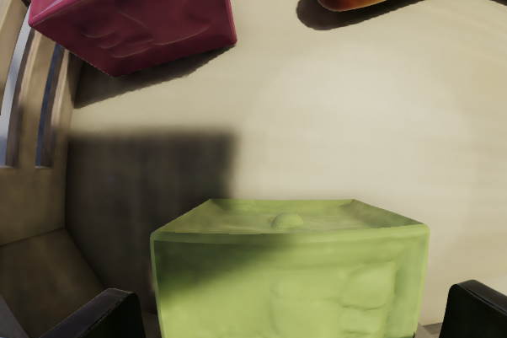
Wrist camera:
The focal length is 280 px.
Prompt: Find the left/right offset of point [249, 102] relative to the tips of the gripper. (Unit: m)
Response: 0.014 to the left

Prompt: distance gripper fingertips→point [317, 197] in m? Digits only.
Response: 0.049

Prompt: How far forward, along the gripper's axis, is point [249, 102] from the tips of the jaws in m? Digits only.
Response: 0.038

